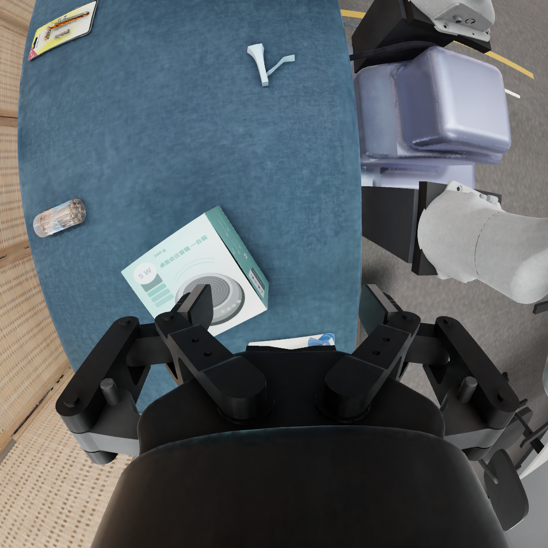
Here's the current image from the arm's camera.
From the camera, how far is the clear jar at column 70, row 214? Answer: 37.3 centimetres
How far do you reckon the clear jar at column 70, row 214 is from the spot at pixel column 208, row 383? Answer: 48.0 centimetres
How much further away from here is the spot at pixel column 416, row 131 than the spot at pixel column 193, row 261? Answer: 9.8 centimetres
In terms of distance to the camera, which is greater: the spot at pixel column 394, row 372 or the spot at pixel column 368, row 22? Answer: the spot at pixel column 368, row 22
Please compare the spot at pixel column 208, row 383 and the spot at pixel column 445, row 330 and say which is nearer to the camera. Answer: the spot at pixel column 208, row 383
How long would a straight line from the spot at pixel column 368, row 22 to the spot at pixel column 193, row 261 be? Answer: 72.9 centimetres
